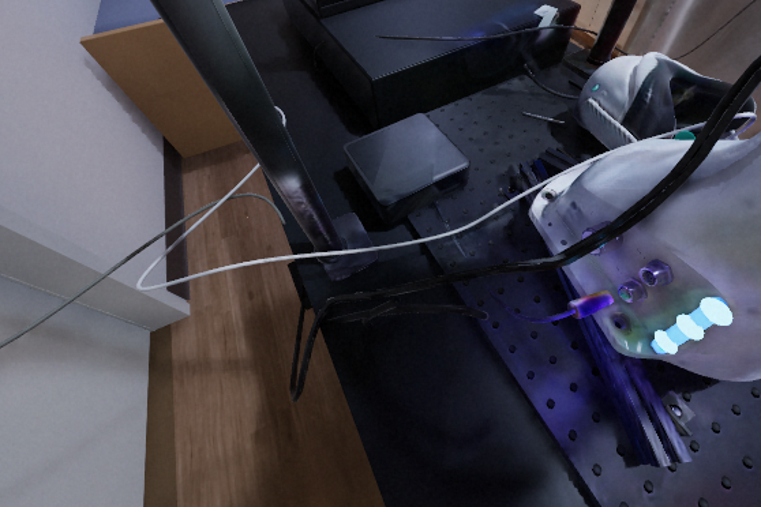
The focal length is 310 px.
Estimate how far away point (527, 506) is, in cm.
23.6
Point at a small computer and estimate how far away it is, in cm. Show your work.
Location: (379, 162)
Edge pixels: (361, 187), (452, 141)
Span in the image = sqrt((452 - 361)^2 + (187 - 141)^2) = 102 px
Physical span ≈ 12.2 cm
Depth = focal length * physical span / span in the image = 310 * 12.2 / 102 = 37.1 cm
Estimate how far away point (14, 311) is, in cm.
70.1
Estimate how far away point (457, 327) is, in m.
0.310
